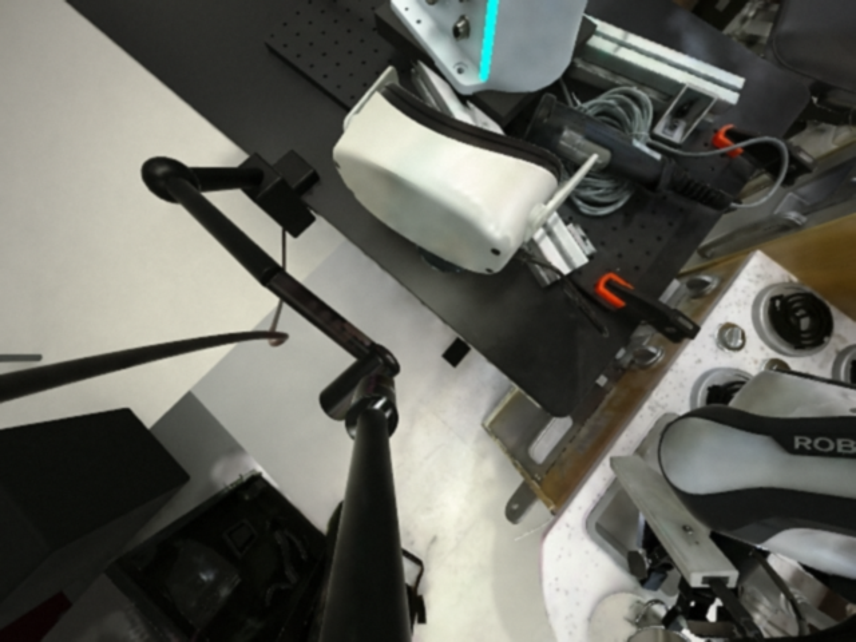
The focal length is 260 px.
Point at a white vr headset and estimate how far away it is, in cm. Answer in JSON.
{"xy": [490, 195], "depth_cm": 17.1}
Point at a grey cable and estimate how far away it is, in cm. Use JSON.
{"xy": [614, 106], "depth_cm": 32.2}
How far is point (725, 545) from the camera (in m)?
0.275
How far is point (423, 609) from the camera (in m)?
0.866
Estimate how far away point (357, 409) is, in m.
0.130
